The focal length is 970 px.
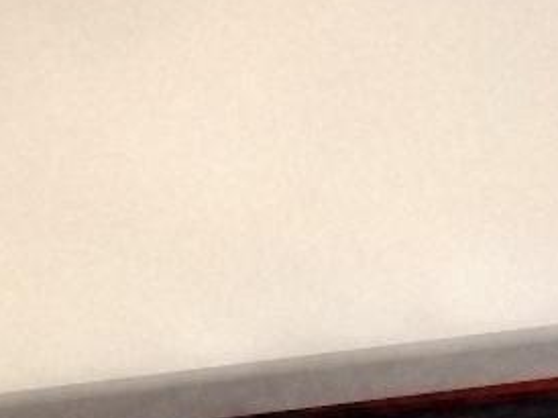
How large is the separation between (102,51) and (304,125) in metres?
0.02

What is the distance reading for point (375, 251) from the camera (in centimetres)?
6.9

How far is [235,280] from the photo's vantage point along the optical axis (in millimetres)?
67

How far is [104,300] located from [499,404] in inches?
2.02

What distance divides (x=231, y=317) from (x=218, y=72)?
0.84 inches

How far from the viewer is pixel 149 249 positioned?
6.8 cm

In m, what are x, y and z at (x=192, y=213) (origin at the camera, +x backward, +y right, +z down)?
(-0.070, -0.006, 0.000)

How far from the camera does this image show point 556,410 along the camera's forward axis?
0.10m

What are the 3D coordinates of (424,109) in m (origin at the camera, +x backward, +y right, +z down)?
(-0.075, 0.011, -0.007)

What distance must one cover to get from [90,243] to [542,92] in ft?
0.12

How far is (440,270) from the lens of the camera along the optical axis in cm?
6.8

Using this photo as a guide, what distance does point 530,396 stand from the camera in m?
0.10

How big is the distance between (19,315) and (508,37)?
4.3 cm

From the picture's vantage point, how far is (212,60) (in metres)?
0.08

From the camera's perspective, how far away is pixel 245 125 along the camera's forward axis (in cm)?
7.4

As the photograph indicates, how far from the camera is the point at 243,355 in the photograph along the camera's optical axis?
6.4 cm

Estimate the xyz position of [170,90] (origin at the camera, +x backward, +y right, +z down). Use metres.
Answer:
(-0.076, -0.008, -0.009)
